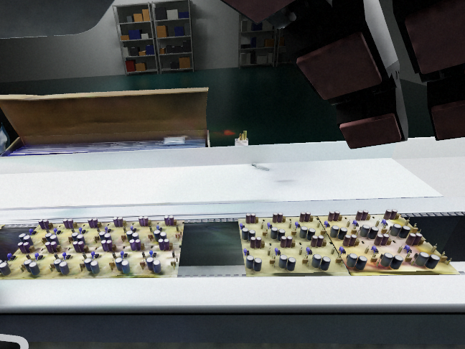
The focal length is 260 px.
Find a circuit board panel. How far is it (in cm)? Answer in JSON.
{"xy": [136, 244], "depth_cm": 45.7}
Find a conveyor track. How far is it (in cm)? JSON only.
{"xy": [211, 313], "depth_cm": 35.4}
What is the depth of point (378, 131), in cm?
13.2
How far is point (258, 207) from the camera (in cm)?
54.9
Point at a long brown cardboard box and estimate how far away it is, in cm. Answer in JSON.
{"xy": [37, 127], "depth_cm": 82.9}
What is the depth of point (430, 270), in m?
0.39
